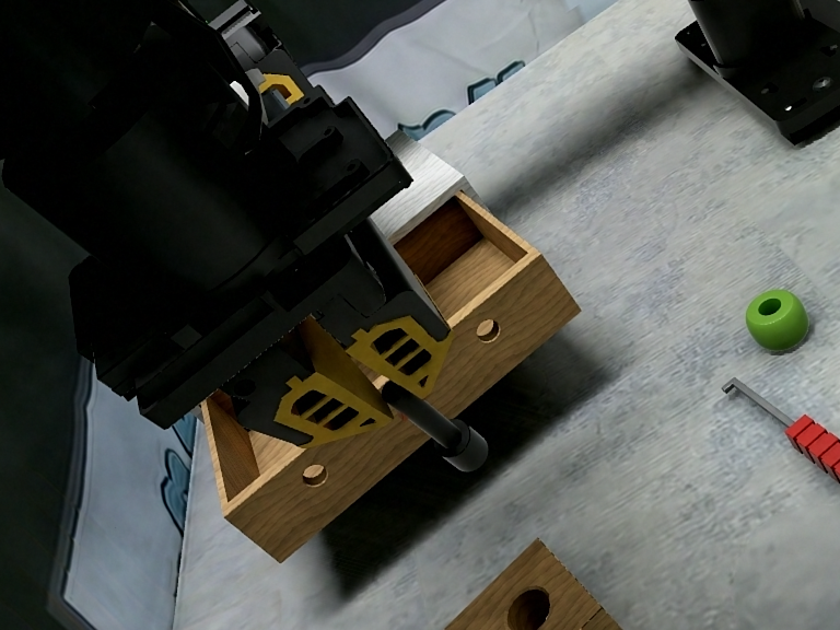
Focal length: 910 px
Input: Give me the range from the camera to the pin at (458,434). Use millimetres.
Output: Roughly 349 millimetres from the viewpoint.
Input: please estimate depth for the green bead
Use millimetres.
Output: 434 millimetres, roughly.
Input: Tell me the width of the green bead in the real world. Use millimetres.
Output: roughly 28 millimetres
